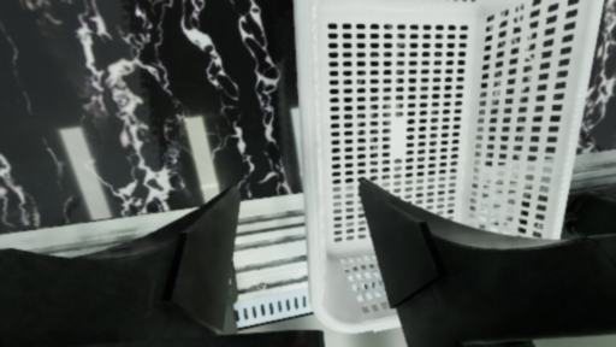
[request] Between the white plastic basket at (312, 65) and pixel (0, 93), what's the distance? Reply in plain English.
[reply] About 0.292 metres.
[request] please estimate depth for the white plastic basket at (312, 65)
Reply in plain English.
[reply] Its depth is about 0.187 metres.
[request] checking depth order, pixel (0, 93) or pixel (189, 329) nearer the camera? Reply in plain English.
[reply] Pixel (189, 329), it seems.
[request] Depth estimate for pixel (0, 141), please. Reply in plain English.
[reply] Roughly 0.246 metres from the viewpoint.
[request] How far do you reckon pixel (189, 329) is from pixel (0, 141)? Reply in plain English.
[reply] Looks like 0.311 metres.
